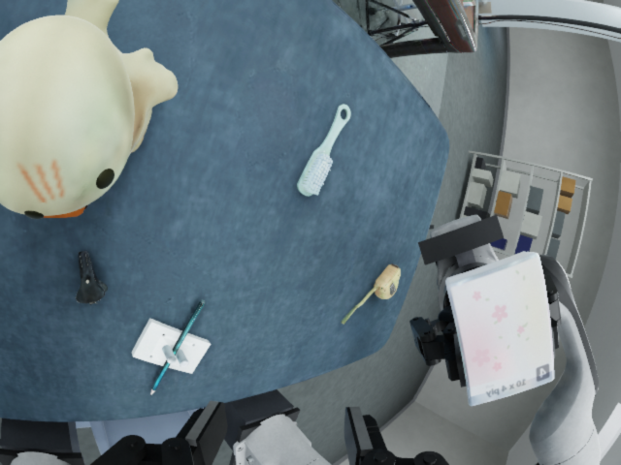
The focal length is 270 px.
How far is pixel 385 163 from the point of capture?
52.8 cm

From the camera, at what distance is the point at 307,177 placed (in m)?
0.391

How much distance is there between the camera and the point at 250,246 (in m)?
0.365

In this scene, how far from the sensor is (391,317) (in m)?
0.772

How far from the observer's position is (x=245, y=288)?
37.7 centimetres

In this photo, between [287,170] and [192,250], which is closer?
[192,250]

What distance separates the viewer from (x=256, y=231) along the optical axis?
1.195ft

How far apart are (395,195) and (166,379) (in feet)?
1.865

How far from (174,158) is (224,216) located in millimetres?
97

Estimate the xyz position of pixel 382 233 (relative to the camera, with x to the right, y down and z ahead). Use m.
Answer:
(0.162, 0.003, 0.592)

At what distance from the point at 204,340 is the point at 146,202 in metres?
0.206

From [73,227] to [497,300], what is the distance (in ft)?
1.137

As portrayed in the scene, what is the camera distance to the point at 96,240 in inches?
8.78

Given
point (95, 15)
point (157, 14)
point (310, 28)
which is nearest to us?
point (95, 15)

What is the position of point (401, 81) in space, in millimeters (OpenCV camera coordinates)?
(194, -323, 496)

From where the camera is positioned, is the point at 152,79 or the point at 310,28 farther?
the point at 310,28

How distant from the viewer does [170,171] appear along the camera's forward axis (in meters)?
0.263
